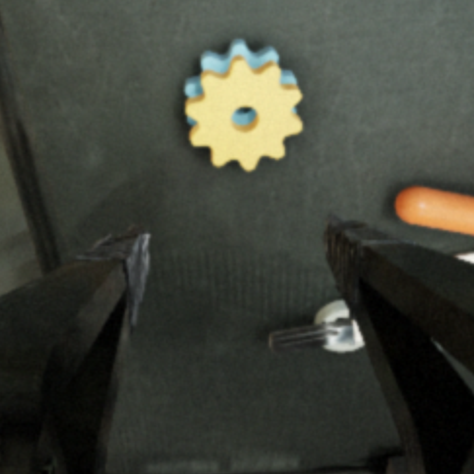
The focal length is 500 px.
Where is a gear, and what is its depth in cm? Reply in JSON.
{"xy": [209, 61], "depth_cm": 22.4}
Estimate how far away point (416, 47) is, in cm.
23.1
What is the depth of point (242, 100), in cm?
22.4
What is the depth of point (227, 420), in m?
0.38
